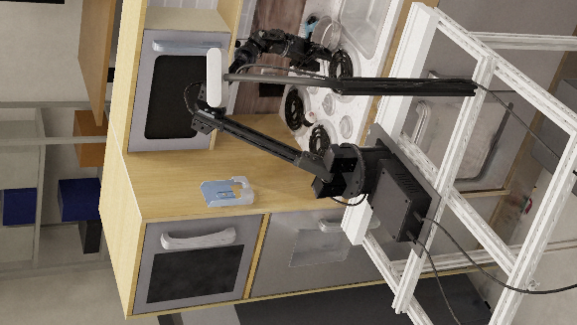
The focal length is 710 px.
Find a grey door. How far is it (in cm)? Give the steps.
Position in the image: (211, 259)
Opposite edges: (139, 268), (251, 259)
Apparent size = sqrt((251 - 139)^2 + (268 - 259)^2) = 112 px
Real size: about 25.7 cm
Distance = focal length * real size / apparent size = 710 * 25.7 / 112 = 162.9 cm
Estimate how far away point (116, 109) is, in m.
1.664
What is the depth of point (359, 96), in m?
1.555
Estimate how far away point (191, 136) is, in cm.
167.7
